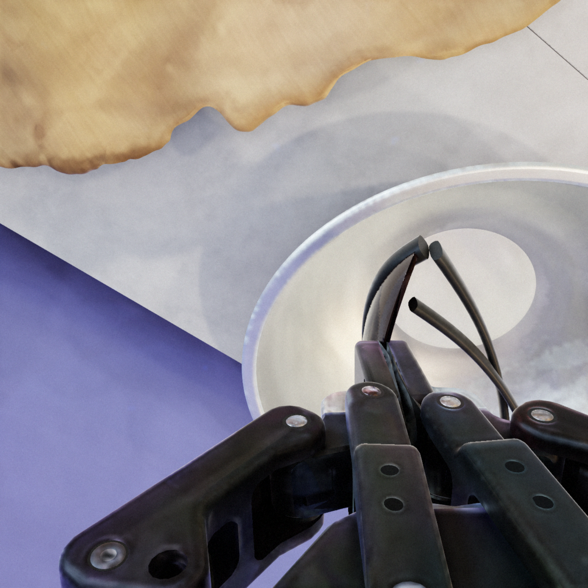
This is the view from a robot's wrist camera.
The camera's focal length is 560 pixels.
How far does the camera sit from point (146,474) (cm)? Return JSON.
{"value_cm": 27}
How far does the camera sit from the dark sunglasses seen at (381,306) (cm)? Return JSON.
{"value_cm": 17}
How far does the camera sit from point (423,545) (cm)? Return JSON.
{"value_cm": 8}
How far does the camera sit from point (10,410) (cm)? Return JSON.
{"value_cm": 26}
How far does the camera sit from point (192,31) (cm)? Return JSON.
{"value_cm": 21}
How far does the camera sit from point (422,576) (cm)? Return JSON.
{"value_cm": 7}
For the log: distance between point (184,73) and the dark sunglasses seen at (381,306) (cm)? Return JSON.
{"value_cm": 12}
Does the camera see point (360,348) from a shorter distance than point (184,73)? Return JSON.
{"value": true}
